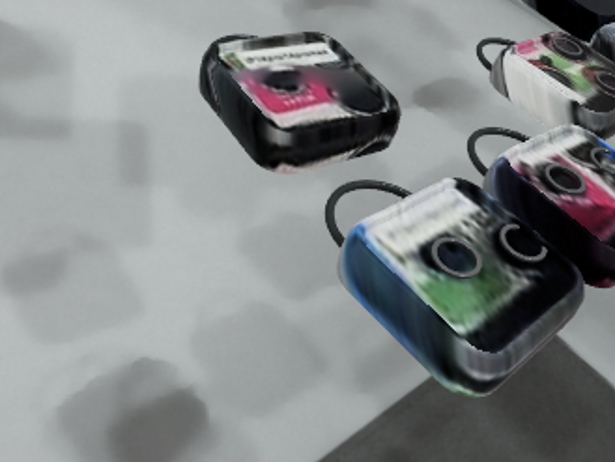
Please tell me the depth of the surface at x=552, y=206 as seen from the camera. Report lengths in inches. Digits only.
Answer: 6.4
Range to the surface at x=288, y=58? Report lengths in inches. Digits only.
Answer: 7.4
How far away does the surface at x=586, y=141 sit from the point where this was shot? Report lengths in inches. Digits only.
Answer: 7.5
